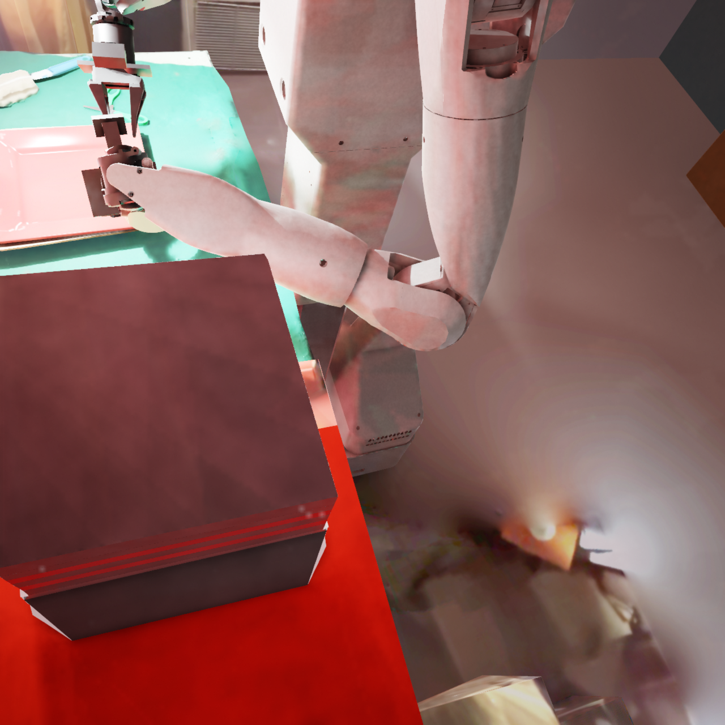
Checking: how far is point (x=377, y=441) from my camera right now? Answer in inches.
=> ~65.7 in
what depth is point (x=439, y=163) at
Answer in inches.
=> ~26.5 in
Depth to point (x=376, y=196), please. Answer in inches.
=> ~40.1 in
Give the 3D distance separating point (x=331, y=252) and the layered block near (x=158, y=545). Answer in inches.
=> ~17.5 in
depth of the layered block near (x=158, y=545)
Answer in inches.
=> ~17.7 in
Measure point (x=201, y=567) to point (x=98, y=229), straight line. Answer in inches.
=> ~26.4 in
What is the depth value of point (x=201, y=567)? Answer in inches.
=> ~21.4 in
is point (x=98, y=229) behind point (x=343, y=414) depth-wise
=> nope
